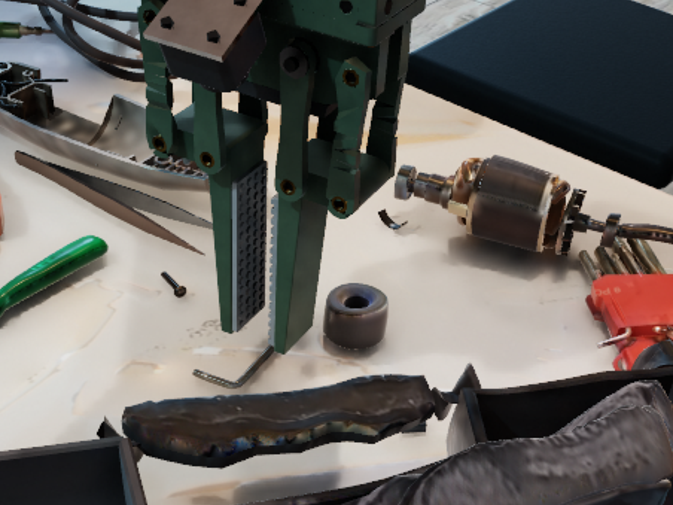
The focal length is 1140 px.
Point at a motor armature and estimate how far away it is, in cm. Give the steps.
Pixel: (501, 201)
Edges: (540, 251), (563, 180)
Size in the image = sqrt((563 - 540)**2 + (251 - 180)**2) = 75 px
Physical size ~ 3.5 cm
Distance = focal length * physical size / size in the image = 1140 * 3.5 / 75 = 53.2 cm
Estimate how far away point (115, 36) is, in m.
0.577
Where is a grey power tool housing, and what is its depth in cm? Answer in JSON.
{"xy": [112, 151], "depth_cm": 56.8}
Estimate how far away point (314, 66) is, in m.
0.365
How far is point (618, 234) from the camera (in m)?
0.524
